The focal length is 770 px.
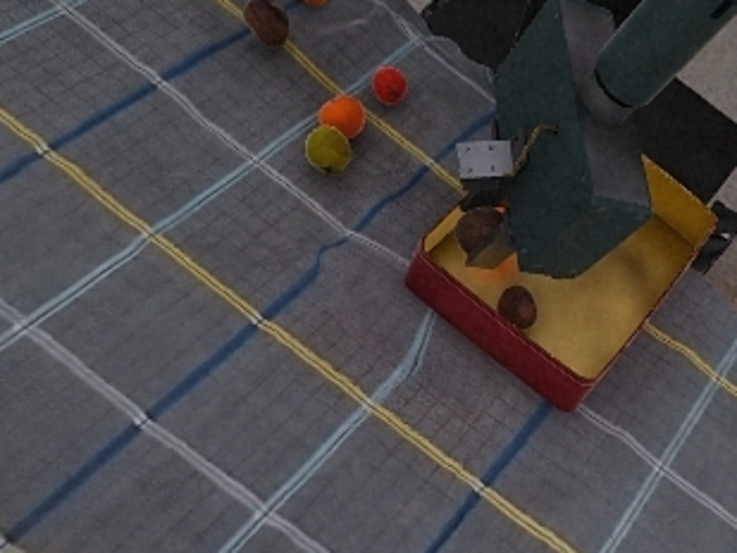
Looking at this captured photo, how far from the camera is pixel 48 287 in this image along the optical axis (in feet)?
1.97

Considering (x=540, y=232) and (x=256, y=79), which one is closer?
(x=540, y=232)

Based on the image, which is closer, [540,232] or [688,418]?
[540,232]

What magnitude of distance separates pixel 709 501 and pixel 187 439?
0.40 metres

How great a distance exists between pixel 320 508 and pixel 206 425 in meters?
0.10

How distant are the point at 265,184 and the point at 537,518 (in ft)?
1.15

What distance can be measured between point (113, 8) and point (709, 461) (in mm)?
641

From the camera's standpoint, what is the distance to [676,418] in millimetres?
605

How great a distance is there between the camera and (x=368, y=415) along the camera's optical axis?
575 mm

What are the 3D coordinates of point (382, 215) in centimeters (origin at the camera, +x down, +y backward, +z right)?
(-4.9, -67.7, 1.6)

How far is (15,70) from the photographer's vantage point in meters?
0.70

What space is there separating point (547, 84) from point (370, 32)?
1.114 ft

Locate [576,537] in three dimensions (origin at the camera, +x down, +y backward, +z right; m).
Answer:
(0.194, -0.537, 0.154)

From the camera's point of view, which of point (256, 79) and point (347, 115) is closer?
point (347, 115)

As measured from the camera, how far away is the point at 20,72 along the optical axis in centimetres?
70.1

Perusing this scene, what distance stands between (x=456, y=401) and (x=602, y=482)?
0.13 meters

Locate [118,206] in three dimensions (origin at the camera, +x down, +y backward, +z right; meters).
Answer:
(-0.049, -0.644, -0.184)

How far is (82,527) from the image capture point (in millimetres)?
507

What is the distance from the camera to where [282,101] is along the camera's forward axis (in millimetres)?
728

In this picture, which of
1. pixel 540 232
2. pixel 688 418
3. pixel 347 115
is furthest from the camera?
pixel 347 115

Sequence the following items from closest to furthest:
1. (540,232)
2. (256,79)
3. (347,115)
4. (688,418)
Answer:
(540,232) < (688,418) < (347,115) < (256,79)

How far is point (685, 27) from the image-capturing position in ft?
1.25

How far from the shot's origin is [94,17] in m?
0.74
